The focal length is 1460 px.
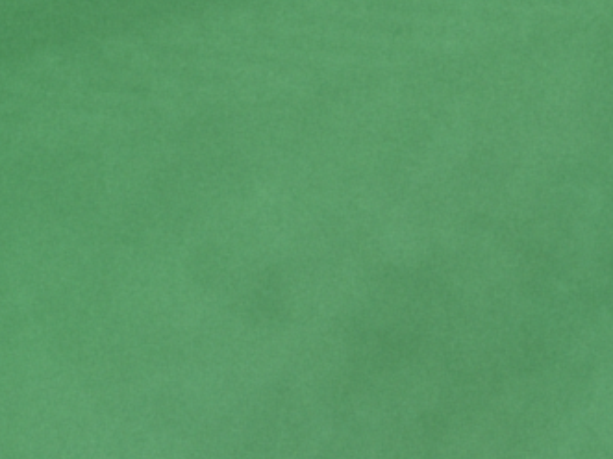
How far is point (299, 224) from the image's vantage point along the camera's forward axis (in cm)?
112.4

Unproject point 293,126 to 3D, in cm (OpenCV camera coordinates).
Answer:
(-1.0, -8.1, 116.4)

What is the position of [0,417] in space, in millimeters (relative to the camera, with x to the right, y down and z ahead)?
(-228, 141, 1107)

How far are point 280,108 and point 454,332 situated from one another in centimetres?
24.3

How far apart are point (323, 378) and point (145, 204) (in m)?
0.212

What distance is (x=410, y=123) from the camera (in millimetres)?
1142

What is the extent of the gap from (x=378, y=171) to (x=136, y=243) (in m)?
0.197

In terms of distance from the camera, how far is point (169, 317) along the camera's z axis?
43.82 inches

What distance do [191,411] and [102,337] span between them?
0.097m

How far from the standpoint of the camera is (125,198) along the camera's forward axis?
3.832ft

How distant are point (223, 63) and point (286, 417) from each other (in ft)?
1.026

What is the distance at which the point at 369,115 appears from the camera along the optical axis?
1.153m

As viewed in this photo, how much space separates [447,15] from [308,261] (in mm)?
236

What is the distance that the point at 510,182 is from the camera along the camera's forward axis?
110.0 cm

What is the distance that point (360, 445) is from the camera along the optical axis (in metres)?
1.034

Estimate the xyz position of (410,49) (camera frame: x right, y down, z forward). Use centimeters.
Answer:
(8.3, -14.4, 117.2)

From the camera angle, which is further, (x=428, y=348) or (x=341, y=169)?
(x=341, y=169)

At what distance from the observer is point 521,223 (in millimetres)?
1083

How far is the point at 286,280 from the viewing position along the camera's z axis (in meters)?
1.105
